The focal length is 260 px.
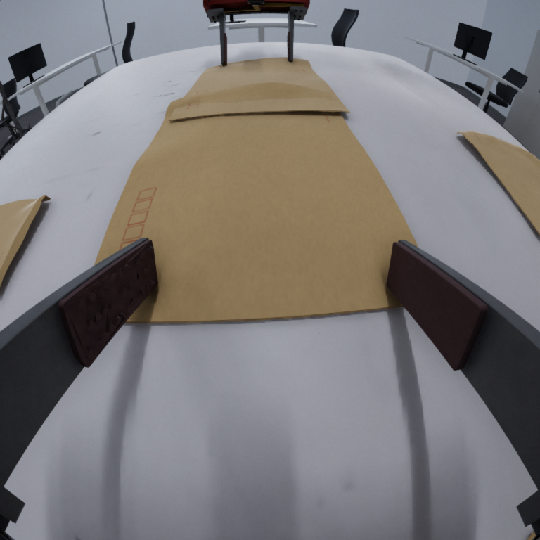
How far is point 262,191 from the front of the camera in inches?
5.37

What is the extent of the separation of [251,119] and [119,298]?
182 mm

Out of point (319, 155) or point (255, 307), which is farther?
point (319, 155)

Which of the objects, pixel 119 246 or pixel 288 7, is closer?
pixel 119 246

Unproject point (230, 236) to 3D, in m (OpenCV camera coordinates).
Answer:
(-0.018, -0.015, 0.119)

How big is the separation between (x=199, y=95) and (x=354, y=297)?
0.802 feet

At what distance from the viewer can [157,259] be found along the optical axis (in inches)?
4.42

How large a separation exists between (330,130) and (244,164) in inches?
3.23

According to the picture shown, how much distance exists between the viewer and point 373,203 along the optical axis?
133mm

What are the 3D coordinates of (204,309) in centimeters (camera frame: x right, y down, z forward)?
(-2.5, 1.5, 9.9)

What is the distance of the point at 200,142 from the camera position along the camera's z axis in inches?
6.70

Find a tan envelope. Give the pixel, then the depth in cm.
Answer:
(502, 162), 17.5 cm

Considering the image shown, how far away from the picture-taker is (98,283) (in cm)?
6.2

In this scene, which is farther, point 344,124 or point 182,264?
point 344,124

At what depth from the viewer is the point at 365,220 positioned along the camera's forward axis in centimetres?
12.6

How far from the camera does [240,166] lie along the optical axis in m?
0.151

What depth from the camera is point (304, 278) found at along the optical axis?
10.7 centimetres

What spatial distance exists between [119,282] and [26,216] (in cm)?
13.9
